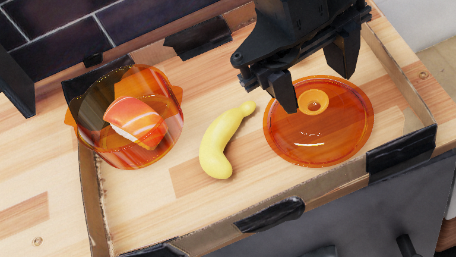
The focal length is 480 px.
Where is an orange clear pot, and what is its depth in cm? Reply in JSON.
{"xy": [133, 157], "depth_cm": 37.7}
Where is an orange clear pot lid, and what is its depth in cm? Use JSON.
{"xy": [325, 130], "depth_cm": 34.8}
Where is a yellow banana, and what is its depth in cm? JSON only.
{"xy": [221, 131], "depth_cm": 37.5}
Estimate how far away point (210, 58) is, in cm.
44.4
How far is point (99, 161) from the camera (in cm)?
41.3
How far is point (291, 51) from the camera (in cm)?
29.8
